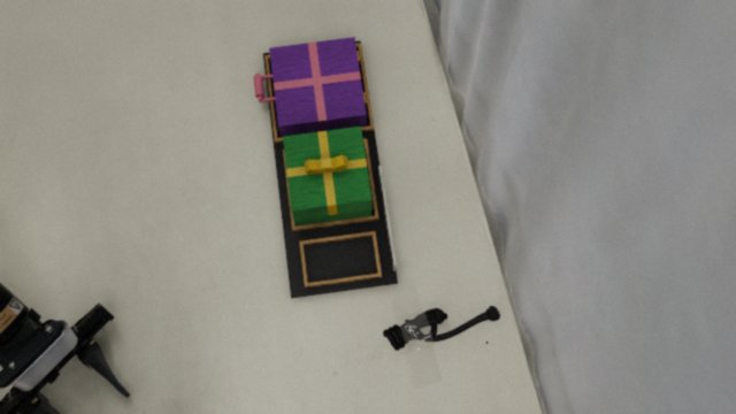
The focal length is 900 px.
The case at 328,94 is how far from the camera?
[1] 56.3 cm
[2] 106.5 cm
[2] 106.5 cm
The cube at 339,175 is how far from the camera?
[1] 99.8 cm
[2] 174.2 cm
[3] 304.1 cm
[1] 99.8 cm
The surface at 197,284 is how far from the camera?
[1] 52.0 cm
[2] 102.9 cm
[2] 102.9 cm
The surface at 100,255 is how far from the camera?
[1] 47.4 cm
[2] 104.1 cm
[2] 104.1 cm
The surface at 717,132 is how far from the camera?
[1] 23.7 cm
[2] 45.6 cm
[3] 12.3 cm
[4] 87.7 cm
[2] 45.6 cm
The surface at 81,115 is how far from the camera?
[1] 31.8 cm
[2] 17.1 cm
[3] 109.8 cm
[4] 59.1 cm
[3] 109.8 cm
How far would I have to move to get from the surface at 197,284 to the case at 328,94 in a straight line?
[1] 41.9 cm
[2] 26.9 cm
[2] 26.9 cm
